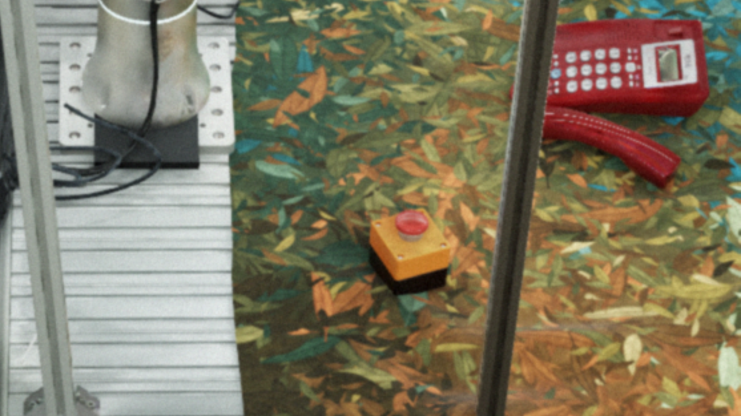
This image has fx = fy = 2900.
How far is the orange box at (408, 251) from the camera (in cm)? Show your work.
Real size: about 10.0 cm
Edges: (398, 214), (420, 292)
Size in the image = sqrt((420 - 398)^2 + (292 - 214)^2) = 81 px
Depth = focal length * real size / size in the image = 2900 * 10.0 / 81 = 358.0 cm
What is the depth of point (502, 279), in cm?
309.2
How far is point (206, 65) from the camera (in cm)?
373.8
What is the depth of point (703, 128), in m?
3.70
